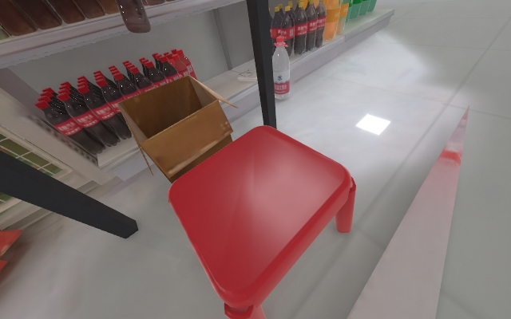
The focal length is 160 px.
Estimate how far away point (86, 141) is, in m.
0.638
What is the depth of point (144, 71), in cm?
76.4
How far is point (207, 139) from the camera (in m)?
0.448
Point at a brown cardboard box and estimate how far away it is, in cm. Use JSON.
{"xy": [172, 130], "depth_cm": 42.2}
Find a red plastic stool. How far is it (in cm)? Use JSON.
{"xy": [249, 211], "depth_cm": 25.2}
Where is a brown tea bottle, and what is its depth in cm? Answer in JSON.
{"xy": [140, 20], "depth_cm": 39.7}
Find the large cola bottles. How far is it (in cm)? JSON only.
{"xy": [308, 33], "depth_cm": 104.3}
